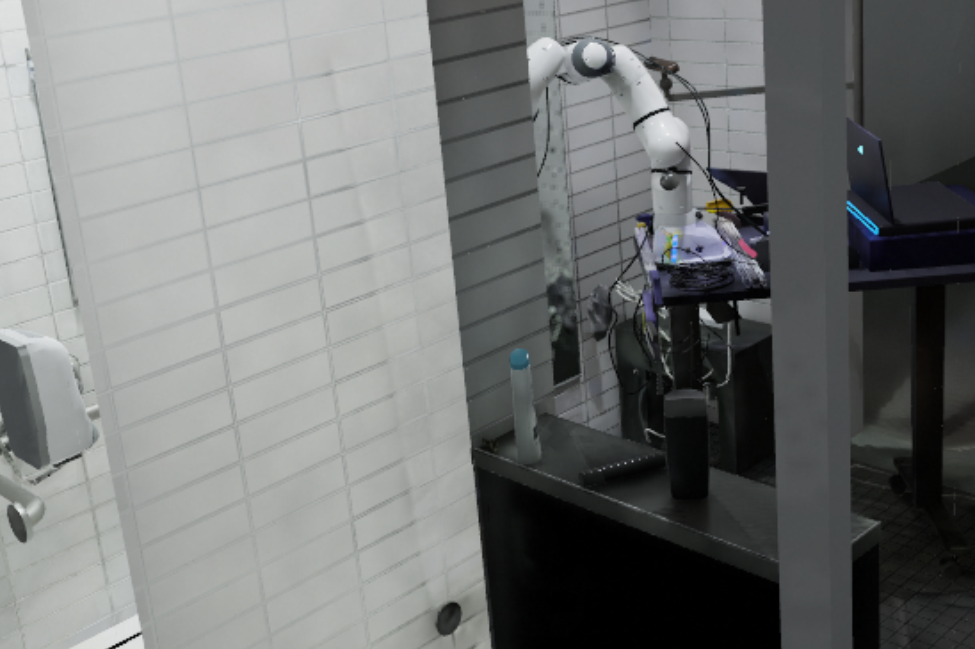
Prompt: What does the dark bottle at (682, 416) measure across?
Response: 0.08m

Prompt: What would a ruler say the dark bottle at (682, 416) is, lengthwise?
Response: 0.20m

Prompt: farther from camera: the white bottle at (523, 390) or the laptop at (872, 189)?
Response: the laptop

Prompt: The dark bottle at (682, 416) — depth?
Response: 2.30m

